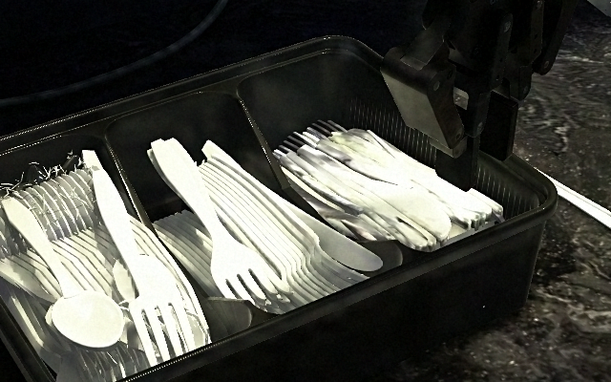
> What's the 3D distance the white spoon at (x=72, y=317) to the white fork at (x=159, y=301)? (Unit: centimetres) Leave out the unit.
4.7
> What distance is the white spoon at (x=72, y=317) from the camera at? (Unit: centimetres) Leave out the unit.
68.3
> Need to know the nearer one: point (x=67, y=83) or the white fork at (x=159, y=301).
white fork at (x=159, y=301)
